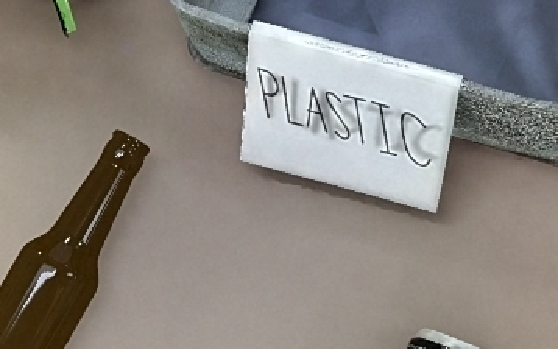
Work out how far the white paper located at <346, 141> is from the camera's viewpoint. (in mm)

1085 mm.

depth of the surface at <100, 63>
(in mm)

1190 mm.

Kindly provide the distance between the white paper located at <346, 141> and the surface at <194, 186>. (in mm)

121 mm.

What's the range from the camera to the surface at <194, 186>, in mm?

1157 mm.

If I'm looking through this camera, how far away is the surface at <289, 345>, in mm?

1120 mm.

